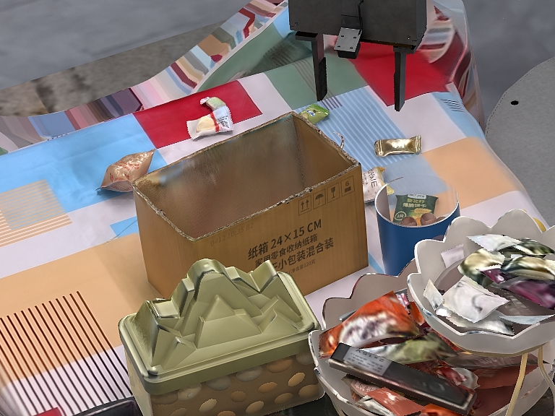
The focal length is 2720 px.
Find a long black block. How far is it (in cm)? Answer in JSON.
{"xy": [416, 386], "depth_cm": 300.2}
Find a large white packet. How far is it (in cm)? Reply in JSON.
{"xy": [474, 310], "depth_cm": 285.1}
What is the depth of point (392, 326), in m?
3.08
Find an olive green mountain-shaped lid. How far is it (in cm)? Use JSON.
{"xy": [158, 346], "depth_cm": 309.1}
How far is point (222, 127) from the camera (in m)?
3.60
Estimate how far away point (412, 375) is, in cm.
301.8
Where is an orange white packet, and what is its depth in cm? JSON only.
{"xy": [366, 323], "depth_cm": 309.0}
